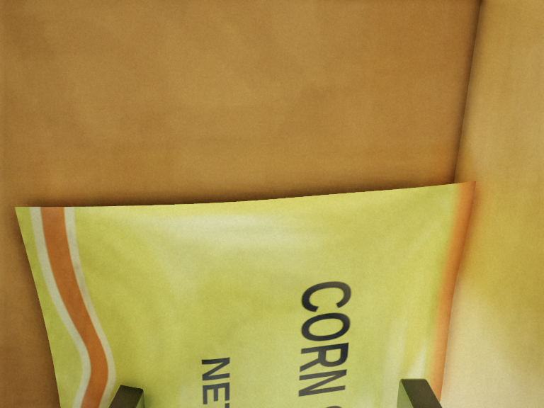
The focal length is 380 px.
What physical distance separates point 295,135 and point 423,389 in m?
0.075

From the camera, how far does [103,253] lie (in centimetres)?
9.2

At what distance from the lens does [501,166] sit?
10.3 centimetres

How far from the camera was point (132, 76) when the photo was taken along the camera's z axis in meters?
0.094

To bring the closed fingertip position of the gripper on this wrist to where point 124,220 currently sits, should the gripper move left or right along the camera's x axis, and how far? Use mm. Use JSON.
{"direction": "left", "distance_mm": 36}

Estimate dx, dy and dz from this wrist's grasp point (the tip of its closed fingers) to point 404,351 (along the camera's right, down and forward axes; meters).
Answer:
(0.040, -0.010, 0.001)

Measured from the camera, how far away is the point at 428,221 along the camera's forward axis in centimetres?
10.9

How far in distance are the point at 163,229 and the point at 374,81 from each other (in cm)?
7.0

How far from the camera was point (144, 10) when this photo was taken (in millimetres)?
90

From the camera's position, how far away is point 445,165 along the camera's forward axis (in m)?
0.119

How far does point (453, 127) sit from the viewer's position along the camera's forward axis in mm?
116

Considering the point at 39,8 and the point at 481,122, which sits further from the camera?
the point at 481,122

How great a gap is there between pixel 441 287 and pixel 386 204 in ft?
0.129

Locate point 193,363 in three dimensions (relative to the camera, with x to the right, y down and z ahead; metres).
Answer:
(-0.020, 0.040, 0.096)

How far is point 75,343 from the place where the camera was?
100 millimetres

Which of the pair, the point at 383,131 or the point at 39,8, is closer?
the point at 39,8

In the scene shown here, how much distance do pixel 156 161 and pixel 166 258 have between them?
0.086 ft

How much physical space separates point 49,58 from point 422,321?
12.7 cm

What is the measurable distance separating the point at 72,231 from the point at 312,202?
0.060 metres

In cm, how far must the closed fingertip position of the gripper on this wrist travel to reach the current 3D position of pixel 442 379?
6.0

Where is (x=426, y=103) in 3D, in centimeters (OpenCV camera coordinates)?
(4.5, -2.9, 11.2)

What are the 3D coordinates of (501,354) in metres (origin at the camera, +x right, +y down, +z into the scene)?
(0.063, 0.042, 0.106)

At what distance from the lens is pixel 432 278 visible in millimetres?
118
